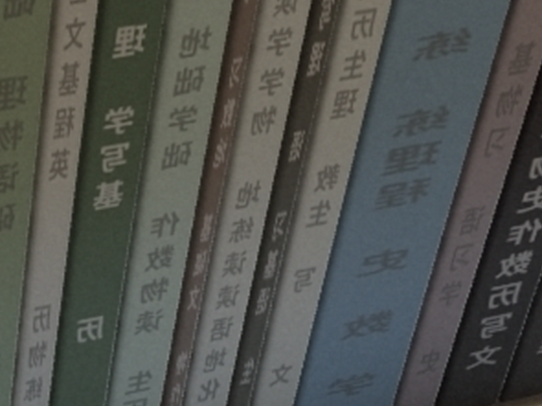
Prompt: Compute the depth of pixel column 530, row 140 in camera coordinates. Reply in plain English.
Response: The camera sees pixel column 530, row 140 at a depth of 21.7 in.

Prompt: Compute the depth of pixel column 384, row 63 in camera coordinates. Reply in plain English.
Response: The camera sees pixel column 384, row 63 at a depth of 20.2 in.

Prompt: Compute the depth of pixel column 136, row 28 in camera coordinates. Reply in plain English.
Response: The camera sees pixel column 136, row 28 at a depth of 18.9 in.

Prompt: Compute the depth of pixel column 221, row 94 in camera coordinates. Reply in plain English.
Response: The camera sees pixel column 221, row 94 at a depth of 19.8 in.

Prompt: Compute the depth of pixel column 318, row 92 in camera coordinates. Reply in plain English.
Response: The camera sees pixel column 318, row 92 at a depth of 20.3 in.

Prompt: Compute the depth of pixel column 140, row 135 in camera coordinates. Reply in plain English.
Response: The camera sees pixel column 140, row 135 at a depth of 19.8 in.

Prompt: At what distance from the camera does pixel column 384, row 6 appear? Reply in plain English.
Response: The camera is separated from pixel column 384, row 6 by 19.7 in.

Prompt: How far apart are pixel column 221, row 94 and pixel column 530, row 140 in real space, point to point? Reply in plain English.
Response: A string stretched from pixel column 221, row 94 to pixel column 530, row 140 would measure 3.2 in.

